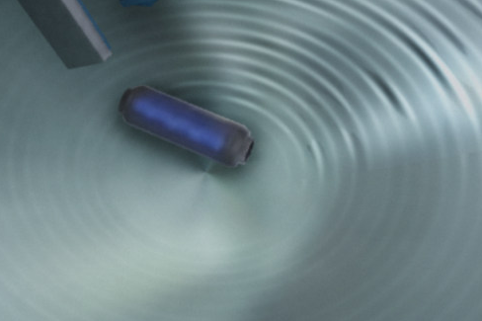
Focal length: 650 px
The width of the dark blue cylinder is two centimetres.
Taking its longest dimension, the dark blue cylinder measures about seven centimetres.
